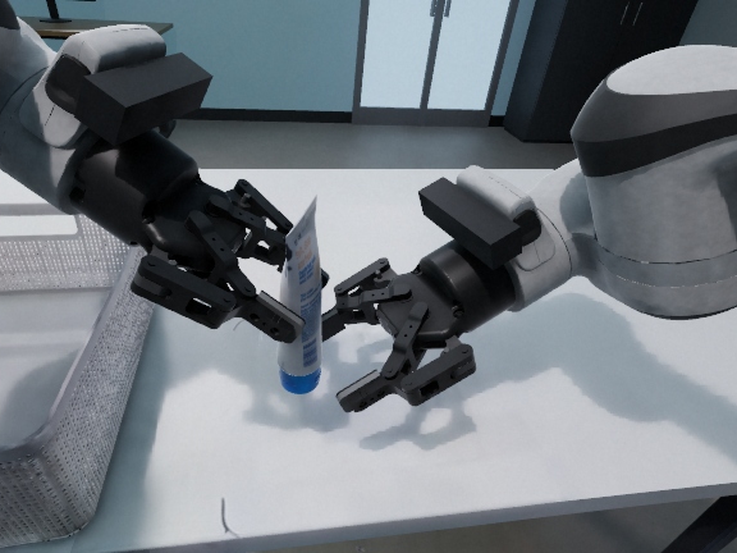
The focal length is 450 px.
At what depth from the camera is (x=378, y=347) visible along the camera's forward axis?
0.534 m

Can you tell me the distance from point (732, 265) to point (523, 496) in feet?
0.789

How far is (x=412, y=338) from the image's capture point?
1.143 feet

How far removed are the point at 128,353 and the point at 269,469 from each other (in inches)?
7.25

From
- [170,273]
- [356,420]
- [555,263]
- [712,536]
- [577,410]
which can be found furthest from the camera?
[712,536]

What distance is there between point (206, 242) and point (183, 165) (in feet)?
0.173

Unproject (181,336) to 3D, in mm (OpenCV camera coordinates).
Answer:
(-223, 71, 511)

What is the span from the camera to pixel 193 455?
15.35 inches

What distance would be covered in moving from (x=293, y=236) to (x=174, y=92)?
10.9 cm

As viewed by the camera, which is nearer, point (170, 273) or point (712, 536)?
point (170, 273)

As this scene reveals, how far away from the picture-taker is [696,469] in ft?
1.468

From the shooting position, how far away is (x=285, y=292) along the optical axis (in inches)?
11.12

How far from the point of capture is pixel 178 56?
0.913 feet

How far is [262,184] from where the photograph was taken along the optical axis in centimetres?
88.8

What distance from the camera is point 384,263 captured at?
1.379ft

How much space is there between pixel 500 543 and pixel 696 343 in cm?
76.4

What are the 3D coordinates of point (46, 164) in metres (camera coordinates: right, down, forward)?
(-0.191, -0.066, 0.248)

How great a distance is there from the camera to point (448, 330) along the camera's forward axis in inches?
13.88

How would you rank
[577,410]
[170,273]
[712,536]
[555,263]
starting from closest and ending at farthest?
[170,273]
[555,263]
[577,410]
[712,536]

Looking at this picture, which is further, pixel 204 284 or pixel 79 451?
pixel 79 451

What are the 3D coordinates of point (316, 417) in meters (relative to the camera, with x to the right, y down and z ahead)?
(-0.053, 0.140, 0.440)

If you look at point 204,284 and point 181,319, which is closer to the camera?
point 204,284

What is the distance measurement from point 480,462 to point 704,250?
0.823 ft
